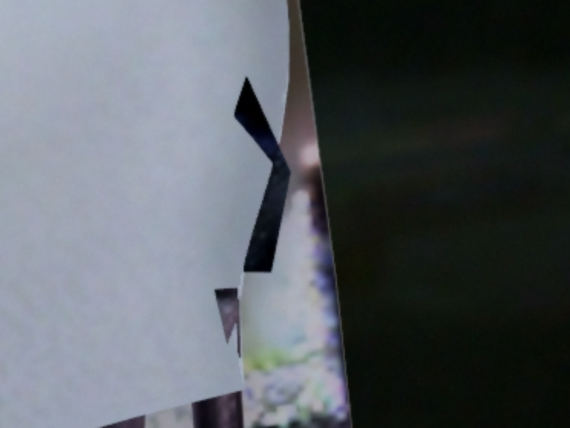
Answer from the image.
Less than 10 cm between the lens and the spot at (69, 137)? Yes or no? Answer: no
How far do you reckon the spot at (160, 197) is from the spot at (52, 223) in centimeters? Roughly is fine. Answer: 2 cm
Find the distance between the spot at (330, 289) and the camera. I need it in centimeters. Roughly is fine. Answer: 23 cm
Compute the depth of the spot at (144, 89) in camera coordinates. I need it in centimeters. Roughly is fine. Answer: 21 cm
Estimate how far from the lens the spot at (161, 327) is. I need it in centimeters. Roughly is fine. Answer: 22 cm
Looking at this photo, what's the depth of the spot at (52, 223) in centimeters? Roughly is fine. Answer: 21 cm
